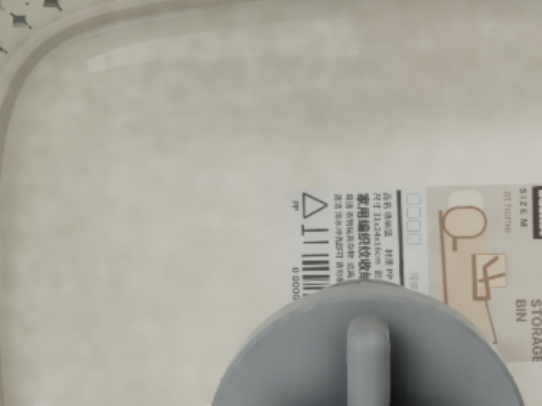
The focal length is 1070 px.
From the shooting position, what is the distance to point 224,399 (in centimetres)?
21.6

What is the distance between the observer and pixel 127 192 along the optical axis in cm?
32.2

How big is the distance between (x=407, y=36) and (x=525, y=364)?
0.336ft

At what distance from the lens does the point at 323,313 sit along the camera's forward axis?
21.1 cm

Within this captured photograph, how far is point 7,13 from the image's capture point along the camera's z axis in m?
0.305

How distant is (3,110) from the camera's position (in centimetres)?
32.6

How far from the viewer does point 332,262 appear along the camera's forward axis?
314 millimetres

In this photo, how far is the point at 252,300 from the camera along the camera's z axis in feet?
1.042

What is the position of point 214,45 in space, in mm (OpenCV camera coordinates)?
(-17, -47, 320)

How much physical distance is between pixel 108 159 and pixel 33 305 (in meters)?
0.050

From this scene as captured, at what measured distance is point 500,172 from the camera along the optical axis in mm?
309

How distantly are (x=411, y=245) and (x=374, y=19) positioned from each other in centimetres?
6.8

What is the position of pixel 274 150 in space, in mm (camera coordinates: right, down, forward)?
(1, -16, 316)

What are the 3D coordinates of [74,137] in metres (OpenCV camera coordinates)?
(-0.058, -0.020, 0.324)

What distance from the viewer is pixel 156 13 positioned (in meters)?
0.322

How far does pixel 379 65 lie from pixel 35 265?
4.68 inches
